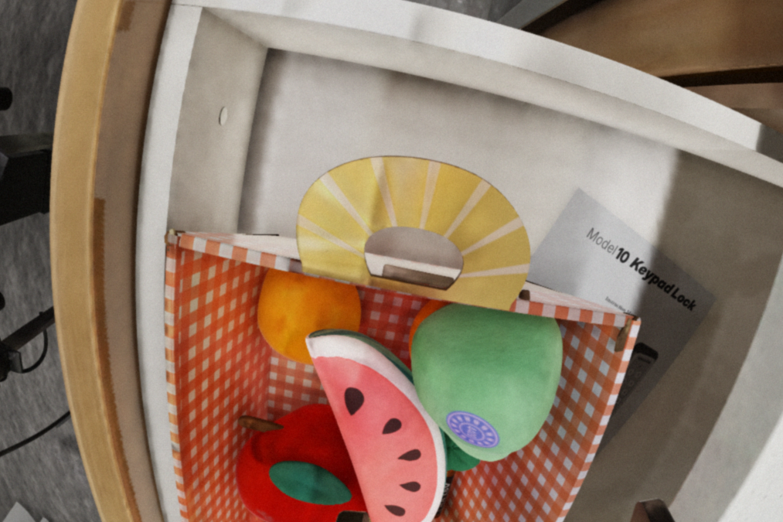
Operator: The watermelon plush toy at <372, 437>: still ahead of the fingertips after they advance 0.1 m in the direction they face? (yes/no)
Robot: no
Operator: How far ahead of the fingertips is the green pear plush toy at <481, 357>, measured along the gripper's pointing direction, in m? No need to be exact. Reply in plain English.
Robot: Along the gripper's pointing direction, the green pear plush toy at <481, 357> lies ahead of the fingertips by 0.07 m.
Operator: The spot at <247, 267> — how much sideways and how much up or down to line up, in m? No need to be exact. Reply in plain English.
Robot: Before approaching the spot at <247, 267>, the arm must first move 0.11 m left and 0.04 m up.
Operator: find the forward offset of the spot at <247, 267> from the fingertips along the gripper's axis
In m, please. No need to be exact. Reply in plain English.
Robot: Along the tool axis, the spot at <247, 267> sits beyond the tool tip by 0.10 m.
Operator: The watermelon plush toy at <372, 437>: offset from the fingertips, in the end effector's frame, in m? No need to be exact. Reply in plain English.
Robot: In the end effector's own frame, reaching the watermelon plush toy at <372, 437> takes a move of 0.05 m left, 0.03 m down and 0.08 m forward.
